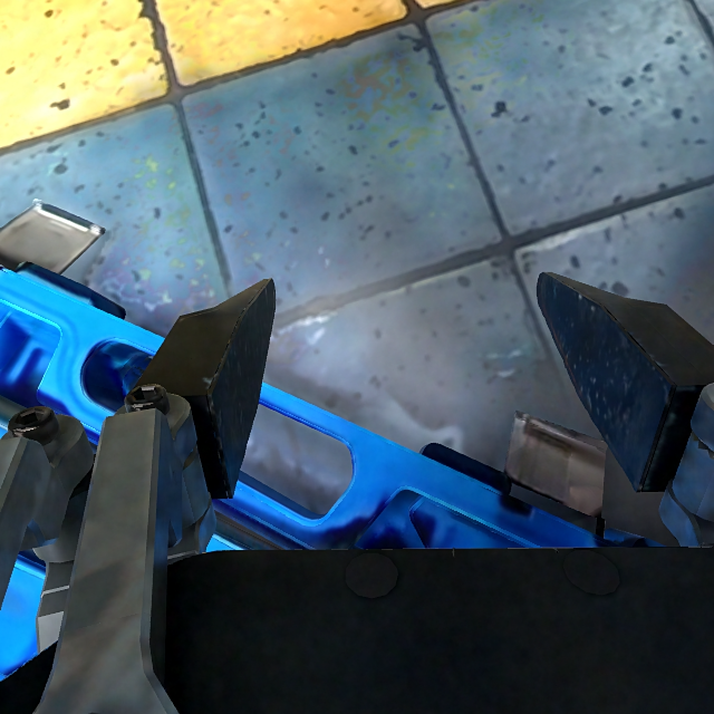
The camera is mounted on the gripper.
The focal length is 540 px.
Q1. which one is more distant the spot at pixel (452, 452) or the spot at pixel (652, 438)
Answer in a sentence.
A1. Seen from the camera, of the spot at pixel (452, 452) and the spot at pixel (652, 438) the further one is the spot at pixel (452, 452).

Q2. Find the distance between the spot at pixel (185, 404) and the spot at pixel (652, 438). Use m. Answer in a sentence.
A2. The spot at pixel (185, 404) and the spot at pixel (652, 438) sit about 0.068 m from each other.

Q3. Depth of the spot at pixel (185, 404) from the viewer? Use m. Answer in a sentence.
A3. The range from the camera to the spot at pixel (185, 404) is 0.072 m.

